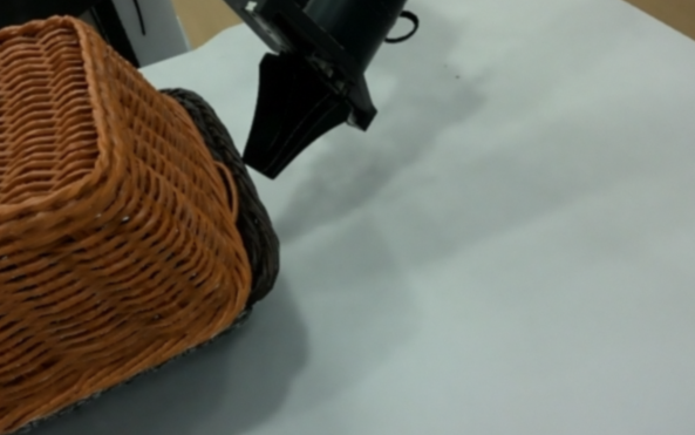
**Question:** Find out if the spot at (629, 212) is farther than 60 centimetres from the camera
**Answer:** No.

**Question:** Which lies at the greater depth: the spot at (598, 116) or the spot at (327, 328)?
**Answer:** The spot at (598, 116).

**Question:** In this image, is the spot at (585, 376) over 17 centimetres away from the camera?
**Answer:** Yes.

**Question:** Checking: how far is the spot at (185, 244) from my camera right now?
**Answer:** 20.2 centimetres.

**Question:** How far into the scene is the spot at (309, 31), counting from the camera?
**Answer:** 29.6 centimetres.

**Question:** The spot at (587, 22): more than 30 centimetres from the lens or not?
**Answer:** Yes.

